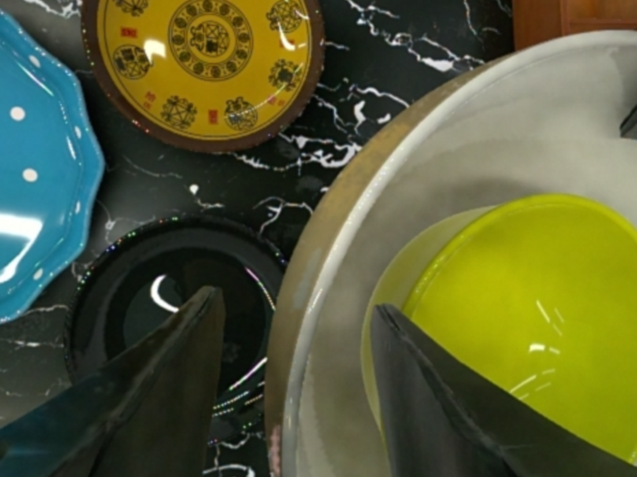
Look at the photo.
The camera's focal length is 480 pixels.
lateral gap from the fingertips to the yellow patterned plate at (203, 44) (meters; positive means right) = -0.06
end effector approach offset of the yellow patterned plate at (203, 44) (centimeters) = 23
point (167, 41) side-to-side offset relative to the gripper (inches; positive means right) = -3
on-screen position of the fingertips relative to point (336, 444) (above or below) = above
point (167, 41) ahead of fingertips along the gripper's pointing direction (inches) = 9
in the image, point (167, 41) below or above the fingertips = above
